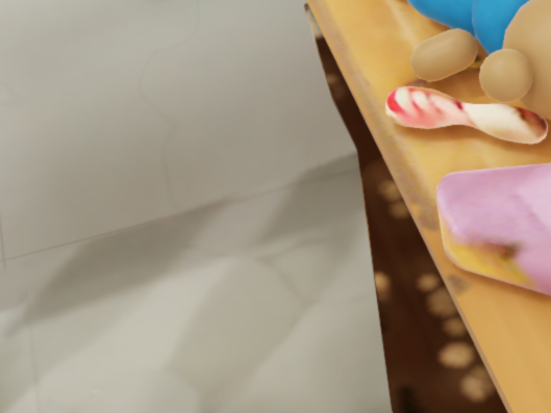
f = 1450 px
| the spot at (473, 34) z distance from camera (cm) | 110.9 |
| range to the striped rattle seen at (422, 109) (cm) | 106.8 |
| the striped rattle seen at (422, 109) → the spot at (531, 91) length (cm) | 8.8 |
| true distance the spot at (457, 103) to the spot at (473, 34) (cm) | 7.0 |
